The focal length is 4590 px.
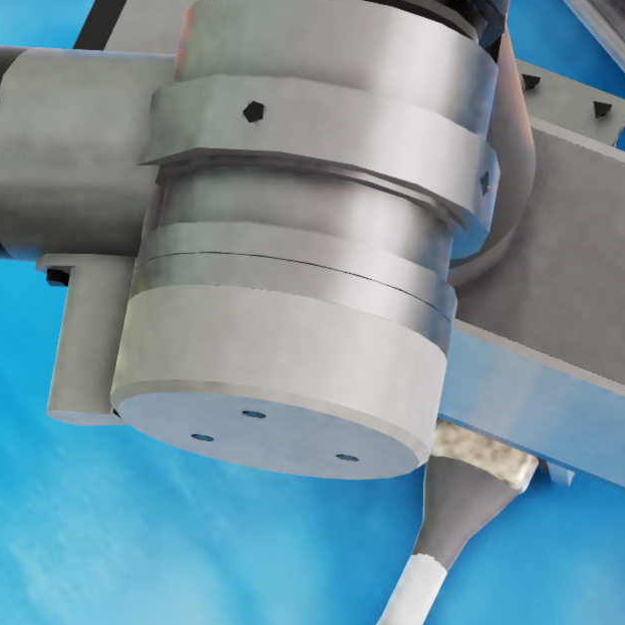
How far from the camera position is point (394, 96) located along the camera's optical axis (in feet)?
2.326

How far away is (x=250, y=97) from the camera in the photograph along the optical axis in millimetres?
705

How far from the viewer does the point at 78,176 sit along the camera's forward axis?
2.384 ft

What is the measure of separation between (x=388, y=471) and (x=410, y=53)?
0.220 feet

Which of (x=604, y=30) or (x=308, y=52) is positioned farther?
(x=604, y=30)

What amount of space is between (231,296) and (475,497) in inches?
12.45

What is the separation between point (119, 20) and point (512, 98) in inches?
4.53

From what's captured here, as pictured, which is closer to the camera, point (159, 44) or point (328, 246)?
point (328, 246)

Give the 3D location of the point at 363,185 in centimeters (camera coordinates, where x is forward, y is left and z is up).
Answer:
(70.7, -0.8, 2.0)

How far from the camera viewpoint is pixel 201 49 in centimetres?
72.0

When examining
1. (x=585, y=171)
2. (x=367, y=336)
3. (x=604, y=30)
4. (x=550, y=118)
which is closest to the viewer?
(x=367, y=336)

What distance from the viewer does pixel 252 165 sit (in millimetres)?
707

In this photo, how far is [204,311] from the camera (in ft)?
2.299

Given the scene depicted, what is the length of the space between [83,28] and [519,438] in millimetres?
124

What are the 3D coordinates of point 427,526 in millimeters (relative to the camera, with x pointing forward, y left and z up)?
(1008, -25, -47)

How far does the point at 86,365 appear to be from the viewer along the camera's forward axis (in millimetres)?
728

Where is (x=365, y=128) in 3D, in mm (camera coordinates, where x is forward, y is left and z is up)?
(703, -8, 28)

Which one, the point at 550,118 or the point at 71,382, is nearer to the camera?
the point at 71,382

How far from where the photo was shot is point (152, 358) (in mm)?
704

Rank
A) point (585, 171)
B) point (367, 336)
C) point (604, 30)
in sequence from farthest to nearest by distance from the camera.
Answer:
point (604, 30)
point (585, 171)
point (367, 336)

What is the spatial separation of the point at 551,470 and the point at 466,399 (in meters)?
0.109

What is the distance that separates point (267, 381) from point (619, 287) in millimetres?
173

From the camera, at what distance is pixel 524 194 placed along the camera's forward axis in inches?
32.82
